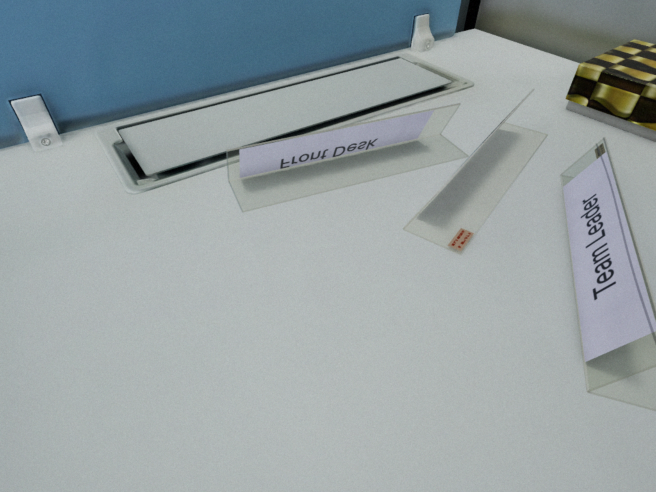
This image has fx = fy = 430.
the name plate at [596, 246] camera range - 324 millimeters
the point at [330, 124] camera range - 524 millimeters
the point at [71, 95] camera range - 477 millimeters
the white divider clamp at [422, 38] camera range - 694 millimeters
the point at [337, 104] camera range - 553 millimeters
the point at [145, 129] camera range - 500 millimeters
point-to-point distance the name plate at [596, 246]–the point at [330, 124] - 320 millimeters
